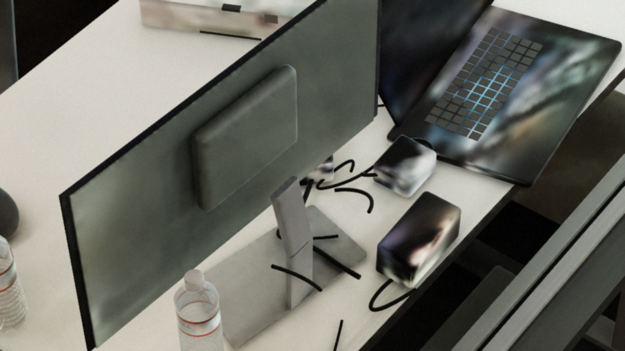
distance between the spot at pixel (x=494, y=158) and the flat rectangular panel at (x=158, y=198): 0.64 m
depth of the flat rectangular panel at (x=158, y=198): 2.17 m
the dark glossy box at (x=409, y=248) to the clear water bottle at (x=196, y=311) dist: 0.35 m
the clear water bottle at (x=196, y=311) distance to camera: 2.23 m
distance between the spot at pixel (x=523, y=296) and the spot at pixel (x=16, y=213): 0.78 m
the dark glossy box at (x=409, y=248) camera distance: 2.41 m
